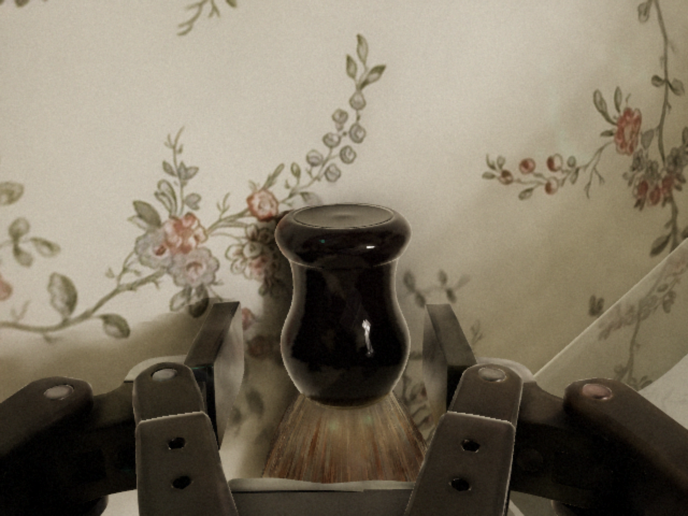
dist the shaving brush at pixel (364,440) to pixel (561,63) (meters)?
That's roughly 0.124 m.

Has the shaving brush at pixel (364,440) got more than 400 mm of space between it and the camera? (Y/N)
N

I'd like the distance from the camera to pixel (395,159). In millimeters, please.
I'd say 175 mm.

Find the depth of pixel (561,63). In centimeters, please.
18.1 cm from the camera.

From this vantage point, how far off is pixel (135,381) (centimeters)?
About 11.6 cm from the camera.

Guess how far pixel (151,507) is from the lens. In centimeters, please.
I'd say 7.7 cm.

